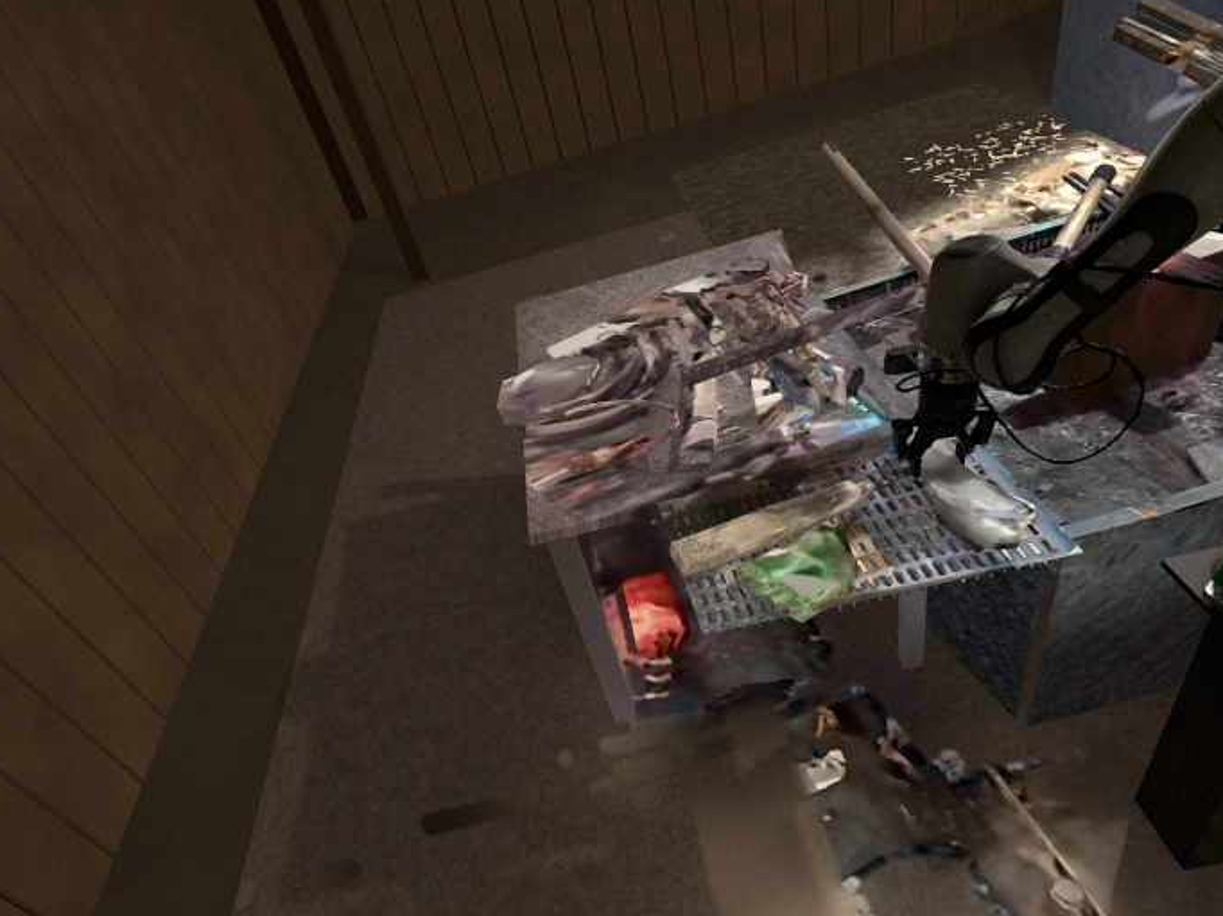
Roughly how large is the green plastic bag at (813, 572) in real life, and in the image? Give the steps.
Actual size ~ 14.1 cm
Endpoints: (766, 596), (853, 553)
Size in the image = sqrt((853 - 766)**2 + (596 - 553)**2) = 97 px
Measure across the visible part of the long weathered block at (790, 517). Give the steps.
Actual size ~ 33.8 cm
Endpoints: (674, 562), (874, 485)
Size in the image = sqrt((874 - 674)**2 + (562 - 485)**2) = 214 px
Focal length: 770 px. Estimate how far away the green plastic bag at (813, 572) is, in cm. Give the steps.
Distance from the camera = focal length * actual size / size in the image = 770 * 14.1 / 97 = 111.9 cm
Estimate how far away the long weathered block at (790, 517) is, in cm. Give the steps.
Distance from the camera = focal length * actual size / size in the image = 770 * 33.8 / 214 = 121.6 cm
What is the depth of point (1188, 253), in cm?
142.9
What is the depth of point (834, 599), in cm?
109.2
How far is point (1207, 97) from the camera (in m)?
0.709
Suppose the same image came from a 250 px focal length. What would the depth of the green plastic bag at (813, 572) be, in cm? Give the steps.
Distance from the camera = focal length * actual size / size in the image = 250 * 14.1 / 97 = 36.3 cm
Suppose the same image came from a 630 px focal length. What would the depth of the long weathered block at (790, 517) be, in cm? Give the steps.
Distance from the camera = focal length * actual size / size in the image = 630 * 33.8 / 214 = 99.5 cm
